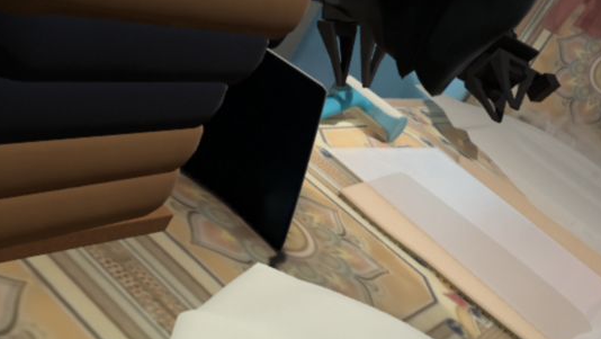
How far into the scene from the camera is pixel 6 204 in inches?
16.45

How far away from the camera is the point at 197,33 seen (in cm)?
45.8

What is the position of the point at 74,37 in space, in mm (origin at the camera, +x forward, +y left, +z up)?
(376, 102, 60)

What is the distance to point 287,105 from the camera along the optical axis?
0.66 metres

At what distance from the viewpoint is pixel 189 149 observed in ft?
1.74

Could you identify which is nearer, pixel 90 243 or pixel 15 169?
pixel 15 169

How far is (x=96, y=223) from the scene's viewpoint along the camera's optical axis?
0.50 m

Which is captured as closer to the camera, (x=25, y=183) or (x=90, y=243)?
(x=25, y=183)

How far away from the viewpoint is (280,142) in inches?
25.92

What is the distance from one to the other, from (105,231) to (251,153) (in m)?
0.17

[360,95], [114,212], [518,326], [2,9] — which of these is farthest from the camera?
[360,95]

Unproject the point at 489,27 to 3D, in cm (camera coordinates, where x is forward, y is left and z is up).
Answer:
(59.5, -13.5, 10.1)

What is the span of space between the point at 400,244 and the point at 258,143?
20.7 cm

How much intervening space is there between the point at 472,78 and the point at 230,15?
774 millimetres

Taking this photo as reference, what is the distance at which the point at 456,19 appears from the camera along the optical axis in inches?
23.80

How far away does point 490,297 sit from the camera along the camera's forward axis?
0.78 metres

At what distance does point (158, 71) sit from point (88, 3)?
0.272 ft
